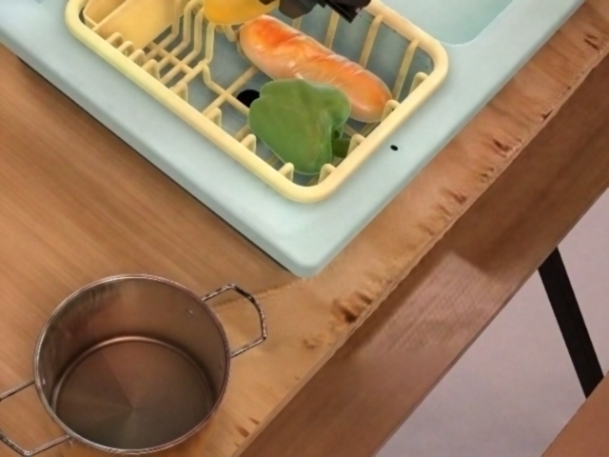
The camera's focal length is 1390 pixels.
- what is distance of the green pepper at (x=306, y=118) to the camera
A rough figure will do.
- 0.75 m
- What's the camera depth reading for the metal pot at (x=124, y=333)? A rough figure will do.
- 0.77 m
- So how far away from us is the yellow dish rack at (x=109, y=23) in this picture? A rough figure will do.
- 0.77 m
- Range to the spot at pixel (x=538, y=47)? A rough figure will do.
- 0.80 m
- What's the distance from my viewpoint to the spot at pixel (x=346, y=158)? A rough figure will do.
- 0.73 m
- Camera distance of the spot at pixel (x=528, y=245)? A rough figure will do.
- 0.84 m
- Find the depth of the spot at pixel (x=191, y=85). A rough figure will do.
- 0.82 m
